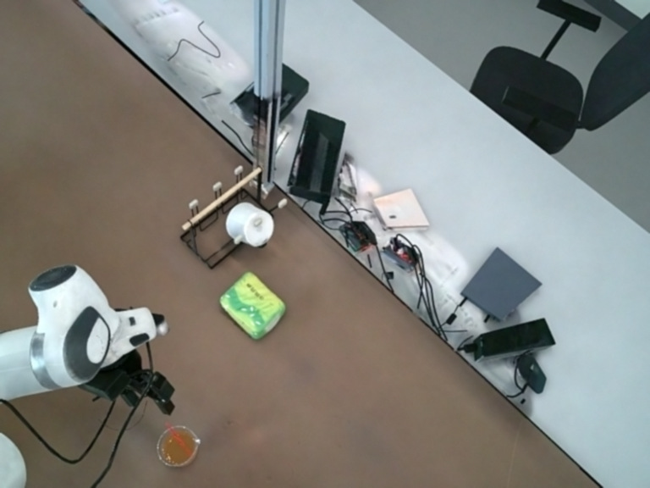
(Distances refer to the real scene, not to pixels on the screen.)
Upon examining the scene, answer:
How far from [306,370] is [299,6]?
1267mm

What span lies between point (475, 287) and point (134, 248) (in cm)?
90.9

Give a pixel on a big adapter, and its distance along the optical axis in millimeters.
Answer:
(486, 347), 1301 millimeters

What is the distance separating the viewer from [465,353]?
1344mm

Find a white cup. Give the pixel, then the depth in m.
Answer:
[248,213], 1.229 m

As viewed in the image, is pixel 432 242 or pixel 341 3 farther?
pixel 341 3

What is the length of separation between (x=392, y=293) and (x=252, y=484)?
0.578 meters

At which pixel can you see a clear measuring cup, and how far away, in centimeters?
(168, 445), 110.9 centimeters

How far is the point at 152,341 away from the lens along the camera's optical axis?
124.5 centimetres

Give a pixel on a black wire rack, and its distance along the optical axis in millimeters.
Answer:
(239, 240), 1176 millimeters

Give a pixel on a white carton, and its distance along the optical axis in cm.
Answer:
(410, 213), 147.2 cm

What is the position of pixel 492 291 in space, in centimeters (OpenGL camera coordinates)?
(45.3, -13.0, -140.5)

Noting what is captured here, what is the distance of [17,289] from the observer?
1252 mm

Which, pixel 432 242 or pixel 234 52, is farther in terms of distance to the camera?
pixel 234 52

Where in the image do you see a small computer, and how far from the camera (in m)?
[504,274], 1.434 m

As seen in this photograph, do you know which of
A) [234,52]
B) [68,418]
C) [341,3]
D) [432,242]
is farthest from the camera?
[341,3]

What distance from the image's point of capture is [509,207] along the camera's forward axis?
1568 mm

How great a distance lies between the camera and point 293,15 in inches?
70.53

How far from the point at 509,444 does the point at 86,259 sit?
3.755 ft

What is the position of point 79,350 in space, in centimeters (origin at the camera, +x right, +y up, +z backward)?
(-34.0, -14.7, -71.7)

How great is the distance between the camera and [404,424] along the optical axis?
1245 millimetres

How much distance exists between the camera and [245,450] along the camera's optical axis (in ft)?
3.838

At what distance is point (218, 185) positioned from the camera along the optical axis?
125.7 centimetres
